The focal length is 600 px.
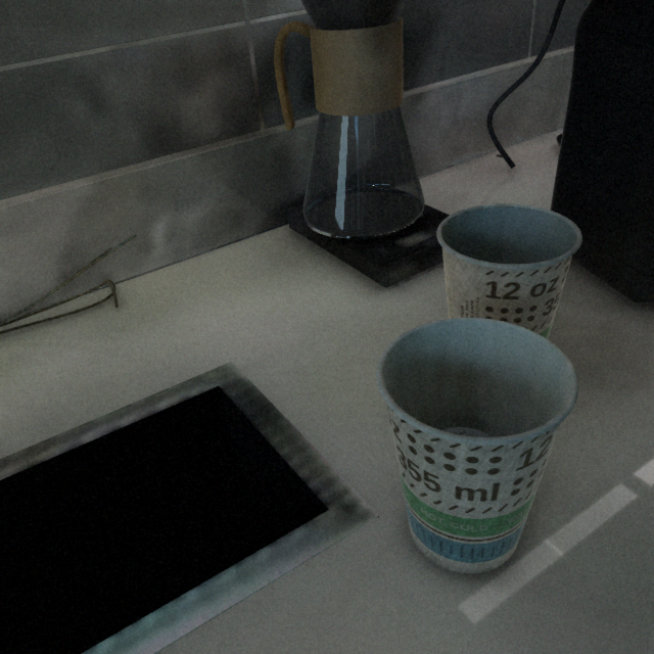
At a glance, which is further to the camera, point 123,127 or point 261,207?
point 261,207

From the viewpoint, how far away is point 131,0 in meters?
0.51

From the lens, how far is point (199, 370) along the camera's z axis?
475 millimetres

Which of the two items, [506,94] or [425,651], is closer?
[425,651]

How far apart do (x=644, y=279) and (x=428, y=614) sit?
322mm

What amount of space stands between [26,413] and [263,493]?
0.19 meters

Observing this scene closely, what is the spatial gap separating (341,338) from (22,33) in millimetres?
355

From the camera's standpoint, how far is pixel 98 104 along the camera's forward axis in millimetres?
536

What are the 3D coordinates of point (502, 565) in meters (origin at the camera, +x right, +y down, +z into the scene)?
(0.093, 0.126, 0.318)

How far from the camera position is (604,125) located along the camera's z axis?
47.8 cm

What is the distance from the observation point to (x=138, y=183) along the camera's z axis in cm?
56.9

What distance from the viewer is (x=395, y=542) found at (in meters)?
0.33

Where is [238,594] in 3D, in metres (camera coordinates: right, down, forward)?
(-0.046, 0.140, 0.315)

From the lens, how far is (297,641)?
29.4cm

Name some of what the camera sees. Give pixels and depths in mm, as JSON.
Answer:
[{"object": "patterned paper cup", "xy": [519, 290], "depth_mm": 362}, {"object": "thin dark wire", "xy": [129, 239], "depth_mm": 519}, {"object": "black power cable", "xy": [548, 43], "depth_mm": 696}, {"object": "glass coffee carafe", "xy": [374, 168], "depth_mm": 551}]

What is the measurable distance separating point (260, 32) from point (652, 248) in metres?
0.41

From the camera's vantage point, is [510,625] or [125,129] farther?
[125,129]

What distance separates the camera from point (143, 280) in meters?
0.60
